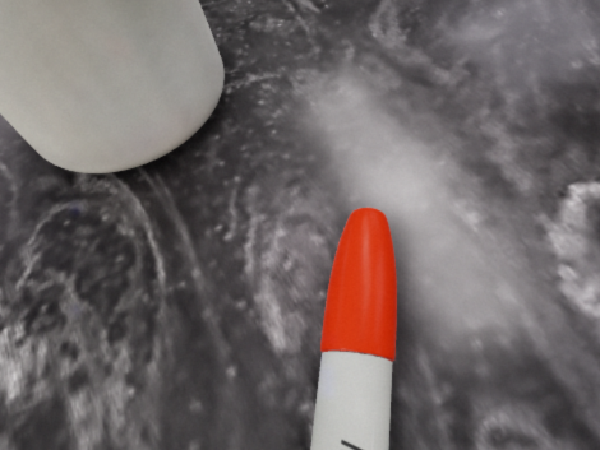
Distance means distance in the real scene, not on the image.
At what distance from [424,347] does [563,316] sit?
0.045 metres

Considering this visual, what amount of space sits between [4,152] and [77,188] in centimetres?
5.4

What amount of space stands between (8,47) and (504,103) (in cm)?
18.7

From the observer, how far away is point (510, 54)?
7.68 inches

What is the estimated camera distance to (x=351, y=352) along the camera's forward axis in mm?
121

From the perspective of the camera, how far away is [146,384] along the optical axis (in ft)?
0.461

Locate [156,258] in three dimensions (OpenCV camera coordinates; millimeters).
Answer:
(-56, 13, 165)

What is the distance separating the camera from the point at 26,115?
15.8 cm

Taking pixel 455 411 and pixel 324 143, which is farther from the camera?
pixel 324 143

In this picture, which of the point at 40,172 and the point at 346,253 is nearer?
the point at 346,253

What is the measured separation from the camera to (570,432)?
11.8 cm

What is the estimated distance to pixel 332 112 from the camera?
0.628ft

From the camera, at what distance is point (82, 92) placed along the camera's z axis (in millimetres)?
149

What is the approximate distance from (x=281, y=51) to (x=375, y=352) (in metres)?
0.164

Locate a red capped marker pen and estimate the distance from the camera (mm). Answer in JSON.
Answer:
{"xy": [351, 409], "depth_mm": 113}

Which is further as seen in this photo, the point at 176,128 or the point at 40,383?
the point at 176,128

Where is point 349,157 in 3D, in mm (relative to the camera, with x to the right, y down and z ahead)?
(21, -29, 177)

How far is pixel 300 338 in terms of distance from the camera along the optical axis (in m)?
0.141
